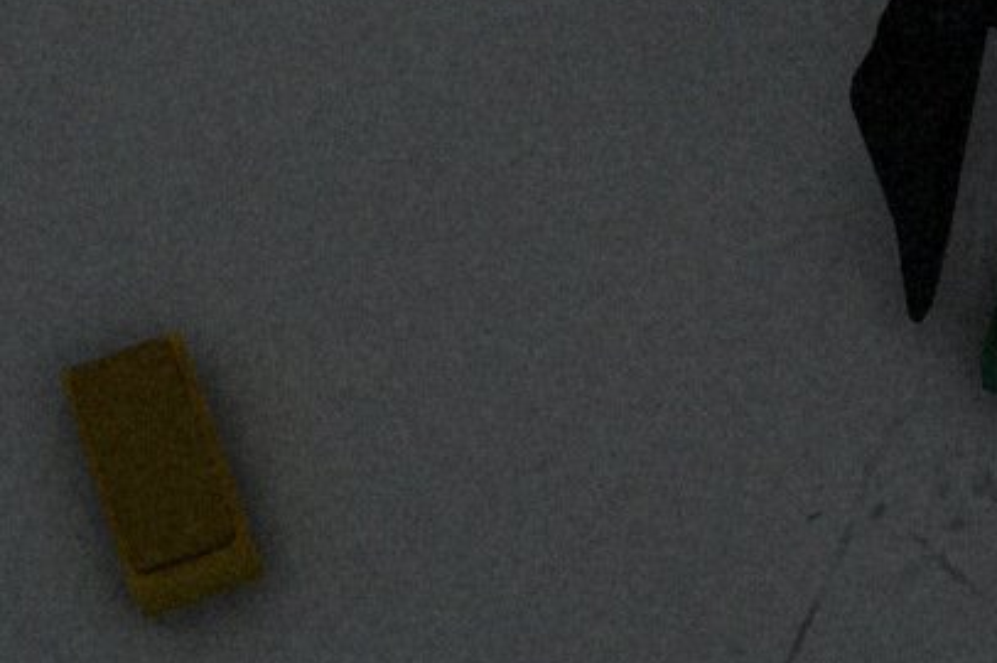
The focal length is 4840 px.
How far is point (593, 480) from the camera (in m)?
1.217
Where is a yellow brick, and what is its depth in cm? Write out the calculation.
Position in the image: (143, 411)
Opposite edges: (120, 351), (202, 599)
Size in the image = sqrt((202 - 120)**2 + (599 - 351)**2) = 261 px
True size ~ 6.6 cm
Depth = focal length * true size / size in the image = 4840 * 6.6 / 261 = 122.4 cm
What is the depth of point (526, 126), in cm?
125.8
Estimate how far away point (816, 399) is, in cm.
122.3
